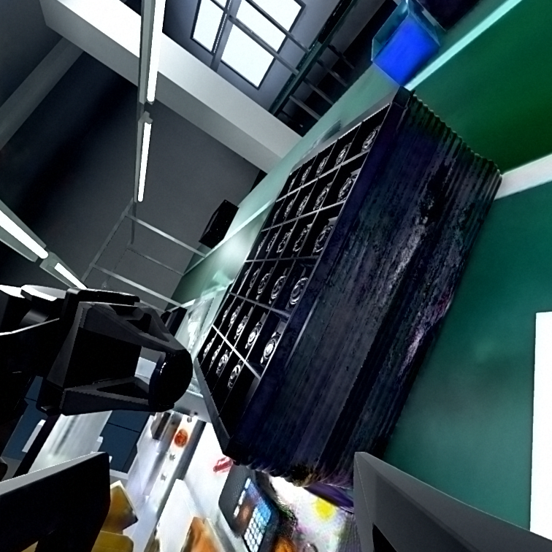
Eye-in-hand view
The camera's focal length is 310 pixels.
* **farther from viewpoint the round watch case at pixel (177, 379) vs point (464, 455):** Point (464, 455)
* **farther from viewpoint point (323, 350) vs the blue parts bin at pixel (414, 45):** The blue parts bin at pixel (414, 45)
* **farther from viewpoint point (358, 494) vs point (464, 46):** Point (464, 46)
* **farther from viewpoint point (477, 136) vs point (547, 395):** Point (477, 136)
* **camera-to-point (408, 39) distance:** 31 inches
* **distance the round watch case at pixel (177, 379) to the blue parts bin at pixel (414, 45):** 38 inches
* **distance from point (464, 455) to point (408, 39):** 36 inches
